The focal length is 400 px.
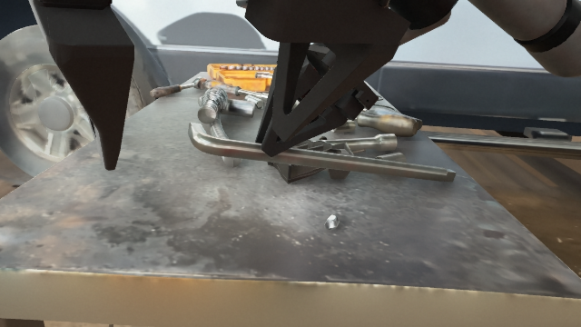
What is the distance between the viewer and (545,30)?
41.2 cm

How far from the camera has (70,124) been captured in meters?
1.877

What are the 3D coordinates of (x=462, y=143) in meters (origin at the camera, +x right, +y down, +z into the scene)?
(0.748, -0.085, 1.741)

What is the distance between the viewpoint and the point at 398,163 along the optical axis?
441mm

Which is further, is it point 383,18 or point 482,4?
point 482,4

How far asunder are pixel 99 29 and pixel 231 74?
3.144 ft

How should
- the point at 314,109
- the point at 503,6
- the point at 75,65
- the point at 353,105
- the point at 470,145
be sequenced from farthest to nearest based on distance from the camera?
the point at 470,145 > the point at 503,6 > the point at 353,105 > the point at 314,109 > the point at 75,65

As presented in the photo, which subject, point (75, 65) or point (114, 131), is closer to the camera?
point (75, 65)

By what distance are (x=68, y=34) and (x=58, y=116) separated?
79.58 inches

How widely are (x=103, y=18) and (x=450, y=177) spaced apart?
434 millimetres

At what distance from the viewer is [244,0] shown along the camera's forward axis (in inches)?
12.53

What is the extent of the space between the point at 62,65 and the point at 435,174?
16.58 inches

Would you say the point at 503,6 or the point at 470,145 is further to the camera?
the point at 470,145

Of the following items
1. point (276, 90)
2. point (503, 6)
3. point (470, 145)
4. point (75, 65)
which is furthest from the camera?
point (470, 145)

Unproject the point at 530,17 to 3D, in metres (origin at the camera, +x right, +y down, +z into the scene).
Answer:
(0.239, -0.145, 0.400)

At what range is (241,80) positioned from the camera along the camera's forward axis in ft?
3.067

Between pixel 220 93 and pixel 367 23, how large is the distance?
0.549 m

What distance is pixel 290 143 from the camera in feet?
1.223

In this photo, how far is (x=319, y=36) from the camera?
146 mm

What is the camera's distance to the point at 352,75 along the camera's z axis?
17.9cm

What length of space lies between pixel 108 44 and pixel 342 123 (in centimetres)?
27.8

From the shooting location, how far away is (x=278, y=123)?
0.224 meters

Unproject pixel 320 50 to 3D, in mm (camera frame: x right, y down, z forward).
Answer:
(25, -95, 337)
